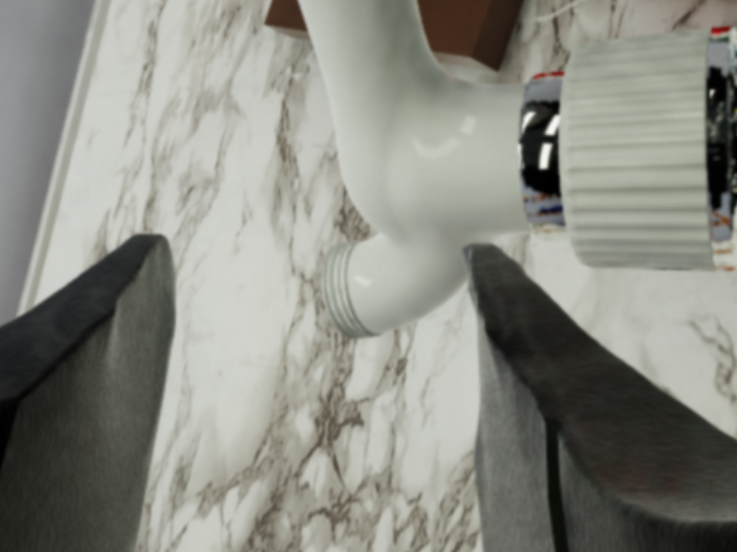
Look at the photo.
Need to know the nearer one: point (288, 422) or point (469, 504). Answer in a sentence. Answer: Point (469, 504) is nearer.
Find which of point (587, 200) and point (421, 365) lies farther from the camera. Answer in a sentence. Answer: Point (421, 365) is further.
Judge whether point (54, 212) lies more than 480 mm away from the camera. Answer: Yes.
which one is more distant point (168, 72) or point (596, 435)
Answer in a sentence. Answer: That would be point (168, 72).
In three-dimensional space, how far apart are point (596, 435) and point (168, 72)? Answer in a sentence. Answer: It comes to 583 mm.
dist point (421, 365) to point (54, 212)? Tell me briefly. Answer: Looks like 377 mm.
